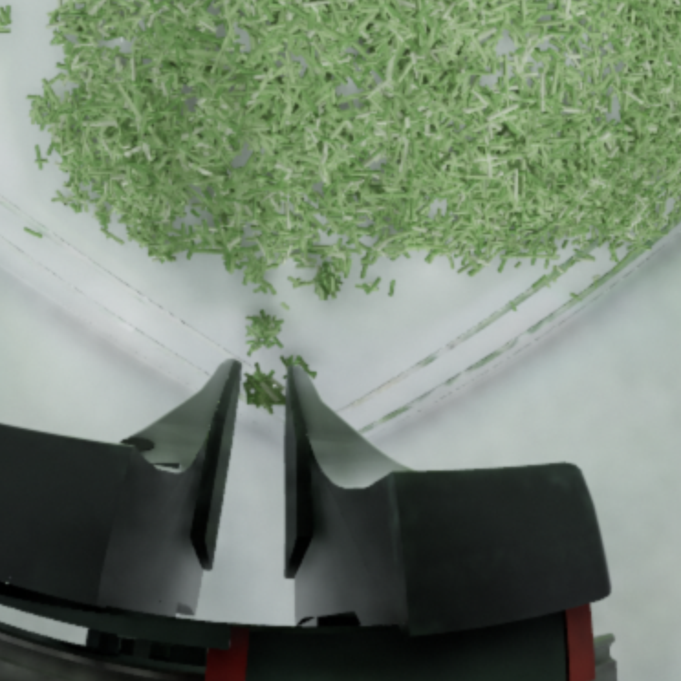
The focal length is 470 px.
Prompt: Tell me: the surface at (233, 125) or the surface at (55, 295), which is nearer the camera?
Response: The surface at (233, 125).

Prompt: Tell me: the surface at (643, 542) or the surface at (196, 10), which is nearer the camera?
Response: The surface at (196, 10).

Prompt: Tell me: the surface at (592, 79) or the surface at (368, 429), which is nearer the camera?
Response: The surface at (592, 79).

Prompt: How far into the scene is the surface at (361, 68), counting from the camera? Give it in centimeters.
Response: Roughly 10.9 cm.

